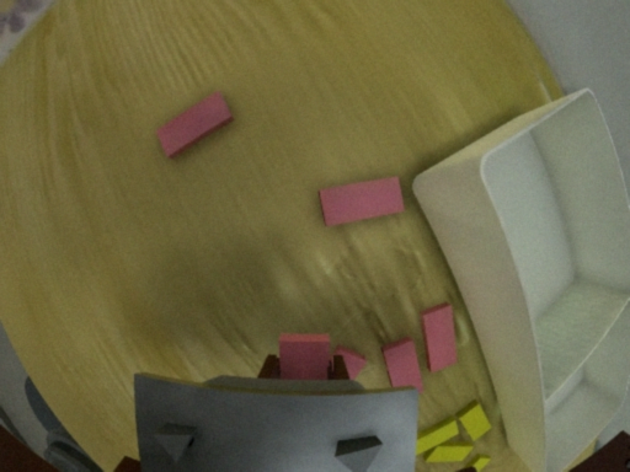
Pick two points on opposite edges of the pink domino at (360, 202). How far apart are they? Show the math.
Actual size ≈ 2.0 cm
Endpoints: (357, 183), (364, 218)
Size in the image = √((364 − 357)² + (218 − 183)²) = 36 px
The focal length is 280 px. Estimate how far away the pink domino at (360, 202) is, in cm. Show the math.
Distance from the camera = focal length × actual size / size in the image = 280 × 2.0 / 36 = 15.6 cm
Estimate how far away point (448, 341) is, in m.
0.155
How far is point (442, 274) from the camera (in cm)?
15.9
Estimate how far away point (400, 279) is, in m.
0.159
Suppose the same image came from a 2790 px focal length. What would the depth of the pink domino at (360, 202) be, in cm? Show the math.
Distance from the camera = focal length × actual size / size in the image = 2790 × 2.0 / 36 = 155.0 cm
